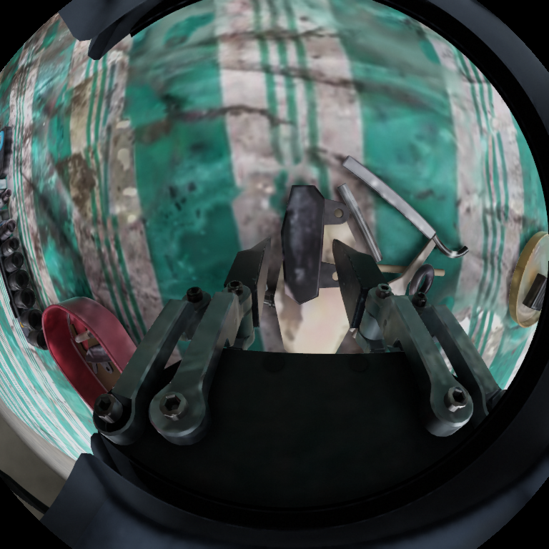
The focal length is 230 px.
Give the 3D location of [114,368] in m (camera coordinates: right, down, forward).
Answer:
(-0.181, 0.106, 0.208)

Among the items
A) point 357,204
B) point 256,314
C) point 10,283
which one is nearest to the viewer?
point 256,314

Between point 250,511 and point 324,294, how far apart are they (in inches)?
5.83

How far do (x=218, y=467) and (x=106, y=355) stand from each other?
0.25 meters

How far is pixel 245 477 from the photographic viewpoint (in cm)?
2.9

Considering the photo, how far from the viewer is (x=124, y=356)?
6.81 inches

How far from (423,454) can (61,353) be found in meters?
0.33

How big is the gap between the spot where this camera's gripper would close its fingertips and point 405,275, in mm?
79

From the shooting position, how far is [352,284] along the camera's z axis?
91 mm

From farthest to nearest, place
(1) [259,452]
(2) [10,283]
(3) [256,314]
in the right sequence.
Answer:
1. (2) [10,283]
2. (3) [256,314]
3. (1) [259,452]

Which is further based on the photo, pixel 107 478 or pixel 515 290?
pixel 515 290

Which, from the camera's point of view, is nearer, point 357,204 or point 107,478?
point 107,478

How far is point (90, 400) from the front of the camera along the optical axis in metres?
0.20

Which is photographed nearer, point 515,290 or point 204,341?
point 204,341

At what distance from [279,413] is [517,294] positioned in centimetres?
25.9

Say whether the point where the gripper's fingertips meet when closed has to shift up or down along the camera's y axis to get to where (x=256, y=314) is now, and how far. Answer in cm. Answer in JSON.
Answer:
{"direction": "down", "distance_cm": 3.4}

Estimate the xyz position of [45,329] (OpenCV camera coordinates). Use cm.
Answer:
(-25.0, 6.0, 16.4)

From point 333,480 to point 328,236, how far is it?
0.453ft

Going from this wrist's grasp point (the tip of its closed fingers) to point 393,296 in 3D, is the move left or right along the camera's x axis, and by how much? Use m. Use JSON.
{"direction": "right", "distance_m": 0.018}

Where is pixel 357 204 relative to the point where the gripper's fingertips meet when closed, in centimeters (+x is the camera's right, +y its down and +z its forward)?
(3.8, -2.6, 0.5)

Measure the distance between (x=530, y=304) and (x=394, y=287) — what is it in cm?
19.2

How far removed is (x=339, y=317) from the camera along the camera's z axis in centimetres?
15.4

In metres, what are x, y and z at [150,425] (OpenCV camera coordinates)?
(-0.024, 0.030, 0.035)

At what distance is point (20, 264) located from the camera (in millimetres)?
172

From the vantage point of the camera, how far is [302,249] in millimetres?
140

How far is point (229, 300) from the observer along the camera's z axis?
0.198ft

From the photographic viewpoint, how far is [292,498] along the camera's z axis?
0.083 ft
